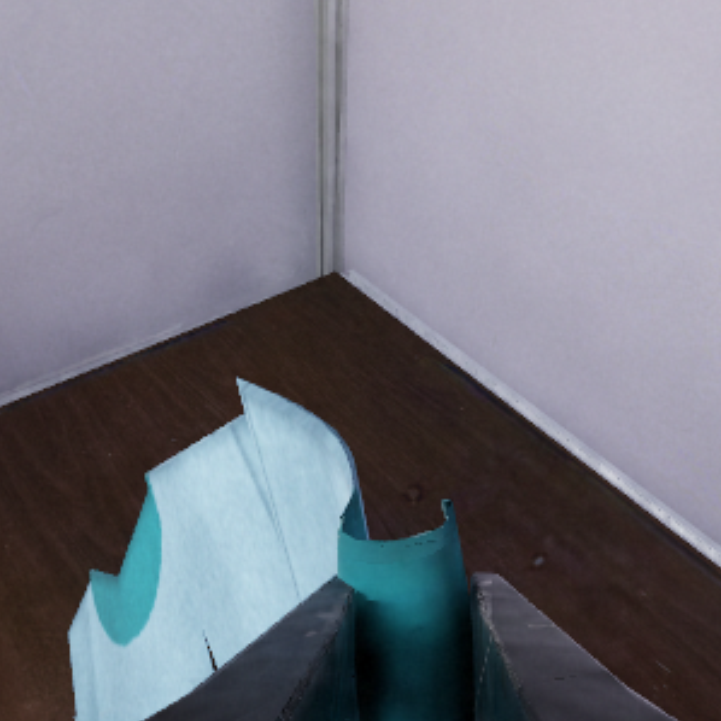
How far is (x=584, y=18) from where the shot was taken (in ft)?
1.930

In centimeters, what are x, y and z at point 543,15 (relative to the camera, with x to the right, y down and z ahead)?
(17.0, -31.6, 62.0)

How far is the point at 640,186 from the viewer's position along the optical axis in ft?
1.995

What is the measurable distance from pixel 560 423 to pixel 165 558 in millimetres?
658

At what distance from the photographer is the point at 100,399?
31.90 inches

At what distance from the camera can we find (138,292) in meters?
0.908

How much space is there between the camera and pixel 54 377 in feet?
2.954

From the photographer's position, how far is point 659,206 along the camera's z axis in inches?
23.61

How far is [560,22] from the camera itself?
60.9 centimetres

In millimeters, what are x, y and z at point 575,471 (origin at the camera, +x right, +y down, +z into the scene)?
(236, 118, 742)

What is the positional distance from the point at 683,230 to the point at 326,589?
612 millimetres

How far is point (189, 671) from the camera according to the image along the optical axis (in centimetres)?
22.5

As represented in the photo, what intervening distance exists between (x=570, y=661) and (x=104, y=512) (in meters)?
0.705

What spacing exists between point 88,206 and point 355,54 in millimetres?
361

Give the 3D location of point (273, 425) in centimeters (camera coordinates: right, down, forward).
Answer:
(-1.6, 1.2, 13.9)

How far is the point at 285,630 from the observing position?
0.185ft
